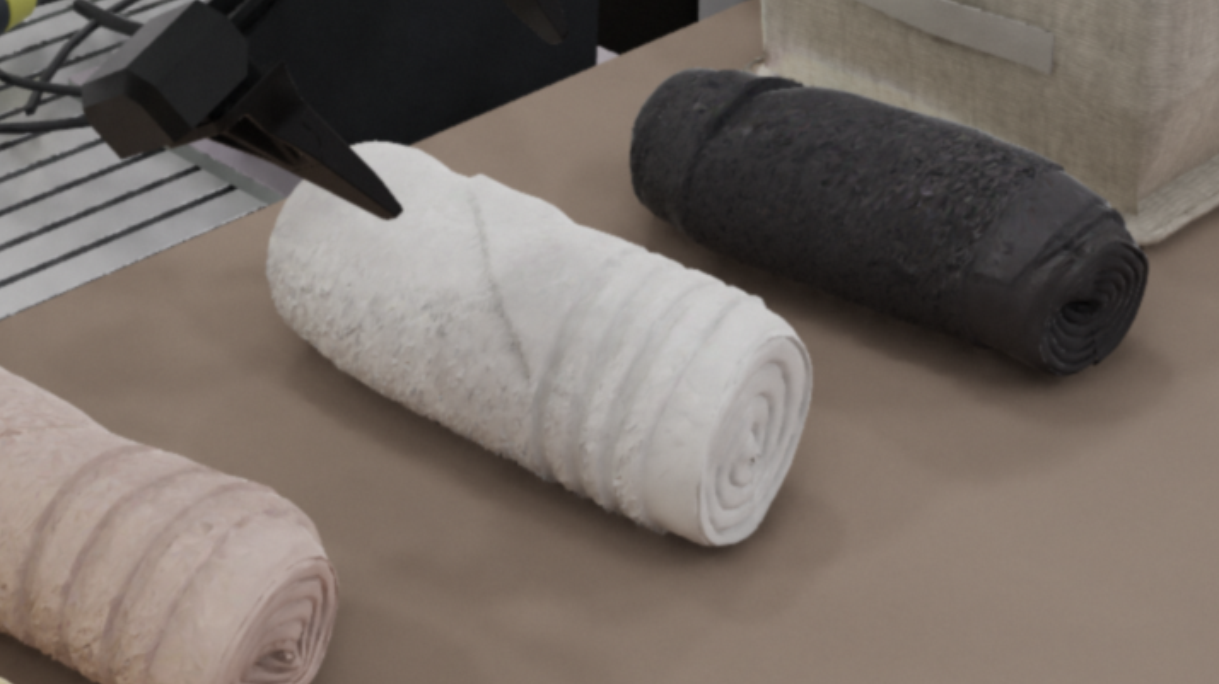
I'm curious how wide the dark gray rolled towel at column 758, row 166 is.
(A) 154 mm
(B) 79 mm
(B) 79 mm
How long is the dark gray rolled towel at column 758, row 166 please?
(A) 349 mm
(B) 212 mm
(B) 212 mm
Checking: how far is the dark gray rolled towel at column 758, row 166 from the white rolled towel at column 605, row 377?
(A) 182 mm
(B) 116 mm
(A) 182 mm
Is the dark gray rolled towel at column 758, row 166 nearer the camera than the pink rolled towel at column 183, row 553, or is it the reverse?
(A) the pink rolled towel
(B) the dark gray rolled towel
(A) the pink rolled towel
